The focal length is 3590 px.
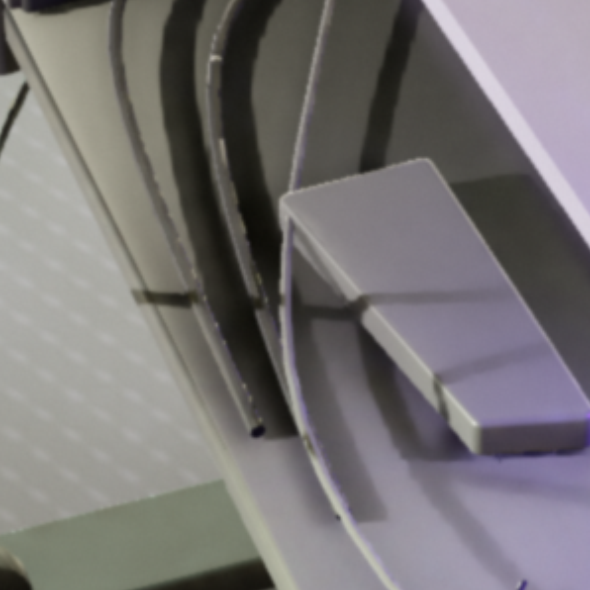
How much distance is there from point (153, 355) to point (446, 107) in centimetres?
105.2

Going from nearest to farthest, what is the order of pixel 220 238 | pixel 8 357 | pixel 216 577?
pixel 220 238, pixel 216 577, pixel 8 357

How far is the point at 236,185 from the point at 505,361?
0.146 m

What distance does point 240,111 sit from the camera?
4.195 ft

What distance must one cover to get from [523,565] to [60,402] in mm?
1206

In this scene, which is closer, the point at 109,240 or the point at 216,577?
the point at 109,240

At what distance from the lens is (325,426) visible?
3.765 feet

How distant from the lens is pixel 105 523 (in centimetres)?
214.7

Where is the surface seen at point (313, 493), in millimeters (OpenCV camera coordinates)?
(6, 62, 1123)

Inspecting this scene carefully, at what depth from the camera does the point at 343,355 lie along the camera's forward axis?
3.853 feet

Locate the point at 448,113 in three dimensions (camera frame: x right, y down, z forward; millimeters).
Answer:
(54, -64, 1274)

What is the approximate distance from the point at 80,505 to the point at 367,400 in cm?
106.6

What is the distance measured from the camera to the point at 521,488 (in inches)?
44.18

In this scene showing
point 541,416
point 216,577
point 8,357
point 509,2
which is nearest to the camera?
point 541,416

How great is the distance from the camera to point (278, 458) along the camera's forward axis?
1.137 m

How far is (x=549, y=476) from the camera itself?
44.33 inches

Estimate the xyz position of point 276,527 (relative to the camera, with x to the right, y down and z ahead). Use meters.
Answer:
(-0.006, 0.072, 1.112)

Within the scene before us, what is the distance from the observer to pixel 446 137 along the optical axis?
1.263 metres

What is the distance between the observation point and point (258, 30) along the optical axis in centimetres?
131.6

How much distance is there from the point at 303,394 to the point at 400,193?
9.4cm

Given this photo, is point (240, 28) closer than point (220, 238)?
No

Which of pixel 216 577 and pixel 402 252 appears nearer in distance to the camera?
pixel 402 252

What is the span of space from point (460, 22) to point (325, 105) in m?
0.059
